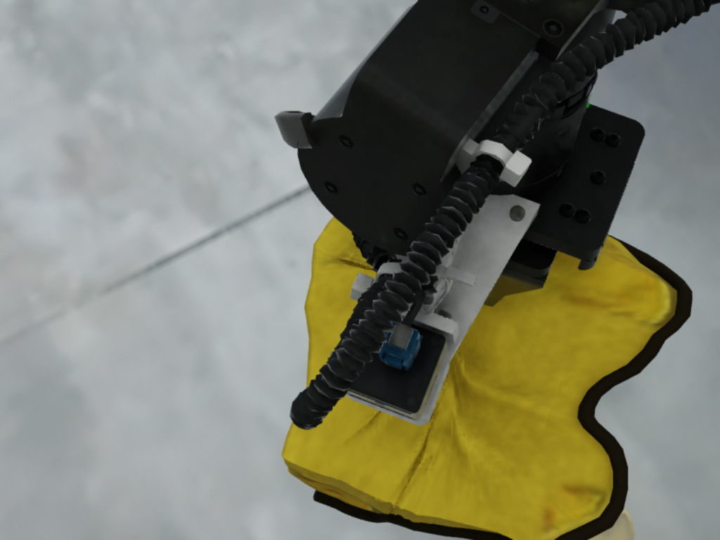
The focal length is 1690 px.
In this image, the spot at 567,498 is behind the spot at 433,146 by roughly 215 mm.
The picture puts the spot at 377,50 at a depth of 483 mm.
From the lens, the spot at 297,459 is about 708 mm away.
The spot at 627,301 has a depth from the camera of 721 mm.
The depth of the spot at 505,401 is 700 mm.
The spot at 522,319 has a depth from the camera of 712 mm.
